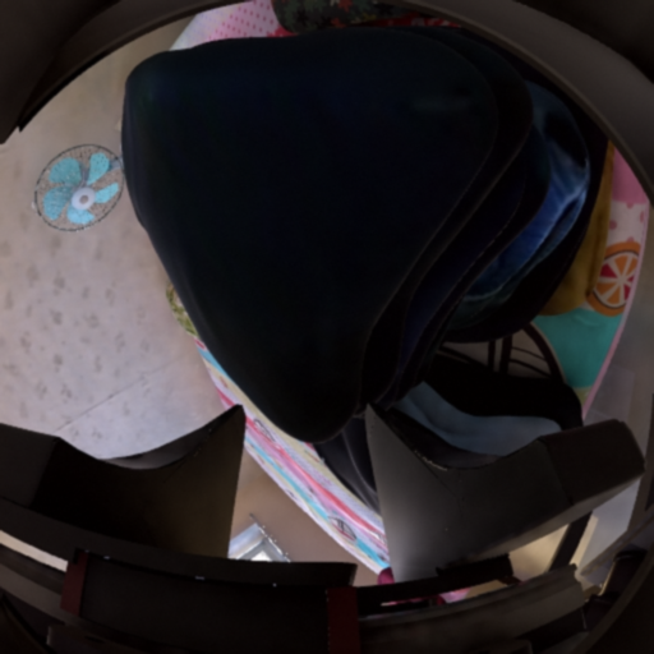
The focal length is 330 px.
Operator: Give me the range from the camera to the folded dark sweater at (330,199). A rough figure will do.
Robot: 0.09 m
Operator: In the actual world, the folded dark sweater at (330,199) is how far from the point at (281,478)? A rough figure will do.
Robot: 1.71 m
Operator: How far does the point at (411,42) lie from the point of view of this shot? A rough figure will do.
Robot: 0.06 m
Operator: The point at (288,7) or the point at (383,321), farther from camera?
Robot: The point at (288,7)
Operator: How far does the point at (281,478) lie from the point of view of this shot? A rough figure will do.
Robot: 1.57 m
Operator: Estimate the real-world distance between the point at (388,452) and the point at (383,321). A rough figure will do.
Robot: 0.06 m
Operator: Give me the depth of the point at (525,256). A rough figure will do.
Robot: 0.15 m
